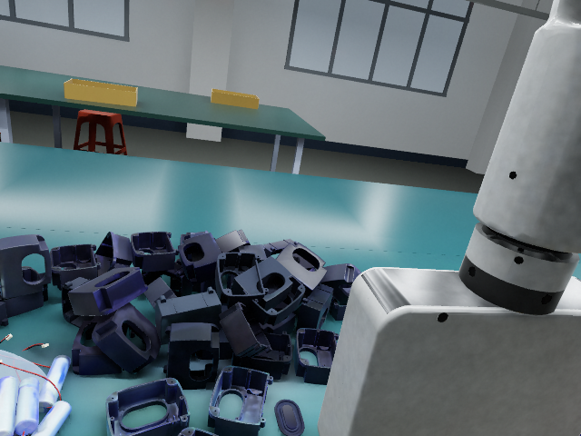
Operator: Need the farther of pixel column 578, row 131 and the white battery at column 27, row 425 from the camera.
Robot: white battery at column 27, row 425
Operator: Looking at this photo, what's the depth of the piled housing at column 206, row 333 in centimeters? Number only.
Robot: 45.3
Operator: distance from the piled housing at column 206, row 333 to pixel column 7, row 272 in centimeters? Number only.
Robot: 28.2
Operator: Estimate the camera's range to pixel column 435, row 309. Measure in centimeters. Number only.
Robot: 17.5
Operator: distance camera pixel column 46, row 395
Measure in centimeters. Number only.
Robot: 40.9
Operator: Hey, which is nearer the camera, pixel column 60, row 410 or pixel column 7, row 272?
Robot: pixel column 60, row 410
